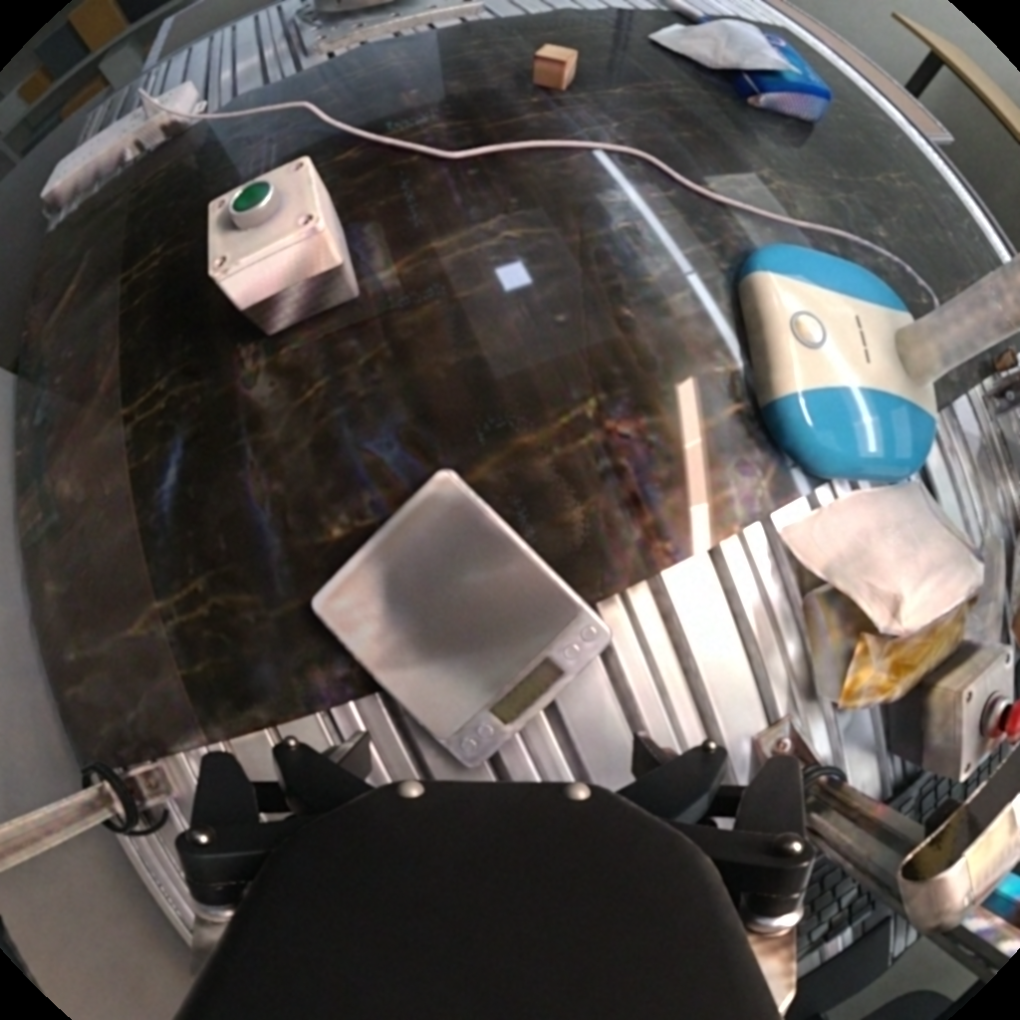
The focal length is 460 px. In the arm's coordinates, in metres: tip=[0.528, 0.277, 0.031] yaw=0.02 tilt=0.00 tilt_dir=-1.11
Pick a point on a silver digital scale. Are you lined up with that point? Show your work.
Silver digital scale: pixel (491, 660)
Going straight down, the gripper lands at: (503, 704)
Offset right in the picture ≈ -0.005 m
Offset up in the picture ≈ 0.025 m
Picture right, in the arm's axes = (cos(yaw), sin(yaw)) = (cos(0.02), sin(0.02)) = (1.000, 0.020)
Picture up, in the arm's axes = (-sin(yaw), cos(yaw)) = (-0.020, 1.000)
Move = offset right × picture right + offset up × picture up = -0.005 × (1.000, 0.020) + 0.025 × (-0.020, 1.000) = (-0.005, 0.025) m
New position = tip + move = (0.528, 0.277) + (-0.005, 0.025) = (0.523, 0.302) m
Distance to move = √((-0.005)² + 0.025²) = 0.025 m
Lined up (within 0.02 m)? 0.025 ≥ 0.02, so no
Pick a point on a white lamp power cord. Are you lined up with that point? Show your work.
White lamp power cord: pixel (447, 154)
Going straight down, the gripper lands at: (503, 704)
Offset right in the picture ≈ -0.042 m
Offset up in the picture ≈ 0.370 m
Picture right, in the arm's axes = (cos(yaw), sin(yaw)) = (cos(0.02), sin(0.02)) = (1.000, 0.020)
Picture up, in the arm's axes = (-sin(yaw), cos(yaw)) = (-0.020, 1.000)
Move = offset right × picture right + offset up × picture up = -0.042 × (1.000, 0.020) + 0.370 × (-0.020, 1.000) = (-0.049, 0.369) m
New position = tip + move = (0.528, 0.277) + (-0.049, 0.369) = (0.479, 0.646) m
Distance to move = √((-0.049)² + 0.369²) = 0.372 m
Lined up (within 0.02 m)? 0.372 ≥ 0.02, so no
